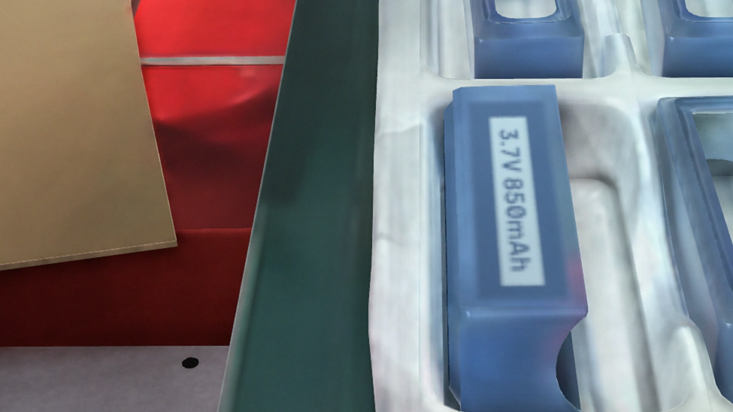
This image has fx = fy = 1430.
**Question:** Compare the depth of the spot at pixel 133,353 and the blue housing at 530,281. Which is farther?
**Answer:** The spot at pixel 133,353

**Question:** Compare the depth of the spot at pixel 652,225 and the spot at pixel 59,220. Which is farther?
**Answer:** The spot at pixel 59,220

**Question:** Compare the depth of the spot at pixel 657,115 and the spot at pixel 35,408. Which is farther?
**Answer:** The spot at pixel 35,408

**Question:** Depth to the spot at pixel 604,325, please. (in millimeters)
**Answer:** 287 mm

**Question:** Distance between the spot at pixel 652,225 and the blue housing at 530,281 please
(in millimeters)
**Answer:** 50 mm

